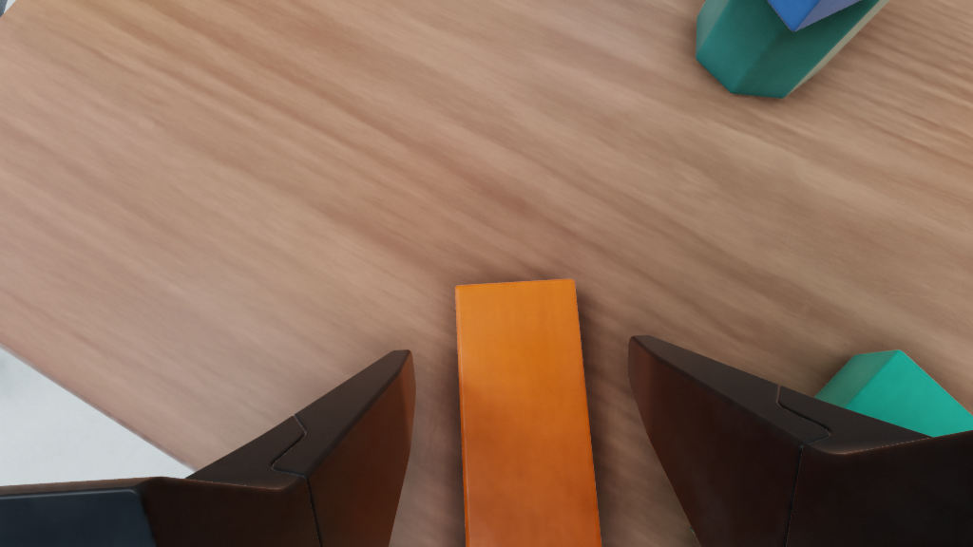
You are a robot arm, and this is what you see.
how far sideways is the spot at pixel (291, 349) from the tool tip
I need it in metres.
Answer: Just about 0.057 m to the left.
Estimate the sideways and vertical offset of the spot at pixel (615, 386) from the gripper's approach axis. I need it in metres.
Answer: The gripper should go 0.024 m to the right and 0.011 m down.
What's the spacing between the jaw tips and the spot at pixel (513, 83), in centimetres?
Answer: Roughly 8.3 cm.
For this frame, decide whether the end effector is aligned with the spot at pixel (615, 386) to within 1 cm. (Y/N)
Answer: N
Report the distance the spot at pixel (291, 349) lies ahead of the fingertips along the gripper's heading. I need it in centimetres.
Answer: Looks like 1.7 cm.
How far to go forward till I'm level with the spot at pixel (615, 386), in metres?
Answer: The spot at pixel (615, 386): 0.010 m.
